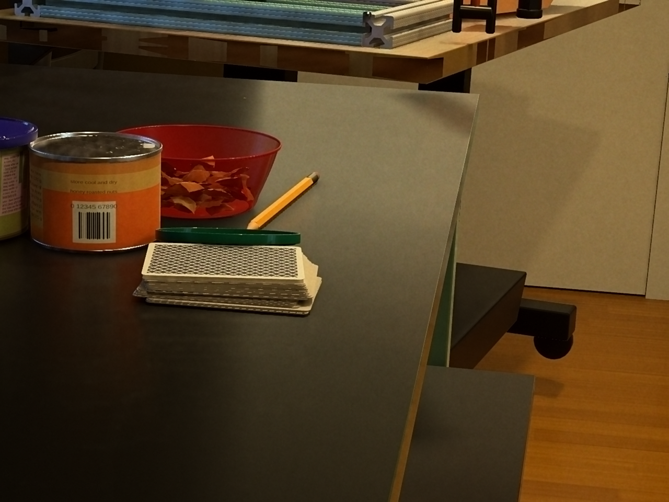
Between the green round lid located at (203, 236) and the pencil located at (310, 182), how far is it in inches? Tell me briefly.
Roughly 9.2 in in a straight line.
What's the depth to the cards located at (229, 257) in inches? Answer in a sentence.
The depth is 31.6 in.
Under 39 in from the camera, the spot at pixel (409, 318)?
yes
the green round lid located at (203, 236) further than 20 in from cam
yes
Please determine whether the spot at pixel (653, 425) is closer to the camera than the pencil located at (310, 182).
no
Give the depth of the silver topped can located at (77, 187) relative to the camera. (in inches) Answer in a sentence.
The depth is 33.1 in.
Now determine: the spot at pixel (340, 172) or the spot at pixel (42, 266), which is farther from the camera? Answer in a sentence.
That's the spot at pixel (340, 172).
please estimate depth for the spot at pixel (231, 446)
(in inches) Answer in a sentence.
It's about 22.9 in away.
